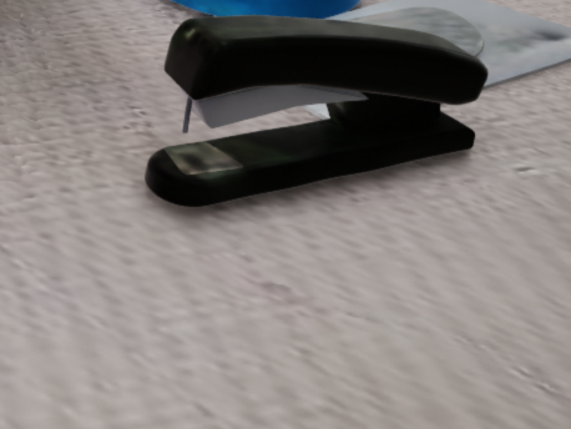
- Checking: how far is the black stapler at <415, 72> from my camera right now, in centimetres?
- Roughly 40.9 centimeters
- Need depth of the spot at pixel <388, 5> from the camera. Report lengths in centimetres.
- Roughly 56.1 centimeters
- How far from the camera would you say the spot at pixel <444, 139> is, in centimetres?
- Roughly 43.3 centimeters
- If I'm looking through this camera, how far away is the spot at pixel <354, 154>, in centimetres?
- Roughly 41.3 centimeters
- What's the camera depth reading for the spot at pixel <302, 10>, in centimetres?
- Roughly 53.2 centimeters
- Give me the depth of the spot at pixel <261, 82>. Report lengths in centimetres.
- Roughly 37.6 centimeters
